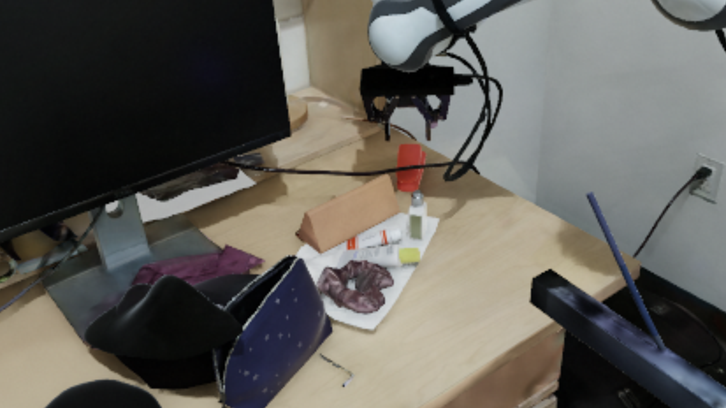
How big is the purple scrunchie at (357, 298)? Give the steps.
Actual size ≈ 9.0 cm
Edges: (321, 273), (382, 294)
Size in the image = √((382 − 321)² + (294 − 273)²) = 65 px
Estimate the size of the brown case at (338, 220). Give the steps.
Actual size ≈ 16.8 cm
Edges: (300, 239), (393, 193)
Size in the image = √((393 − 300)² + (239 − 193)²) = 104 px
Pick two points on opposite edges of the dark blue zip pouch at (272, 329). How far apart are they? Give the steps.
Actual size ≈ 17.4 cm
Edges: (217, 384), (316, 286)
Size in the image = √((316 − 217)² + (384 − 286)²) = 139 px
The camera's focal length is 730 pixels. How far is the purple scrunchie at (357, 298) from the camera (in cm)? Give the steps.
Depth = focal length × actual size / size in the image = 730 × 9.0 / 65 = 101.1 cm
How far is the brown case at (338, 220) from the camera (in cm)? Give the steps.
Depth = focal length × actual size / size in the image = 730 × 16.8 / 104 = 117.9 cm
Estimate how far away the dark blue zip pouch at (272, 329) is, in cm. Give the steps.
Depth = focal length × actual size / size in the image = 730 × 17.4 / 139 = 91.4 cm
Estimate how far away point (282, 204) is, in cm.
124.8
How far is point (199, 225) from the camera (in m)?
1.215
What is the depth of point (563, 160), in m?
2.139
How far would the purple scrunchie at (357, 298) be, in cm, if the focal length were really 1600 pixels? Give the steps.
Depth = focal length × actual size / size in the image = 1600 × 9.0 / 65 = 221.5 cm
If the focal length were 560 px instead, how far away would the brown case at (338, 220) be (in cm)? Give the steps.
Depth = focal length × actual size / size in the image = 560 × 16.8 / 104 = 90.5 cm
